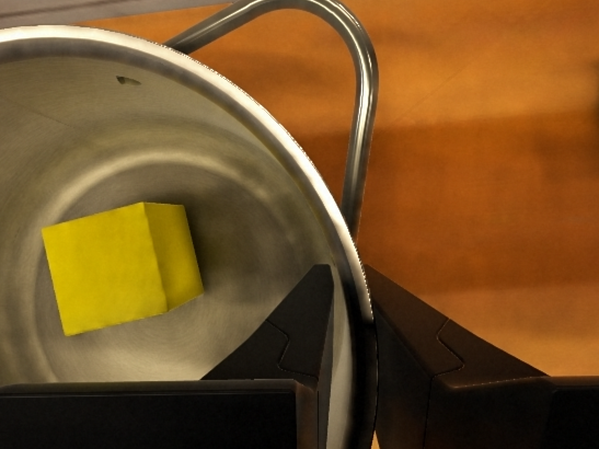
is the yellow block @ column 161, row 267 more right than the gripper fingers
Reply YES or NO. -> NO
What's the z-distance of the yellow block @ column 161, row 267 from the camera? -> around 115 millimetres
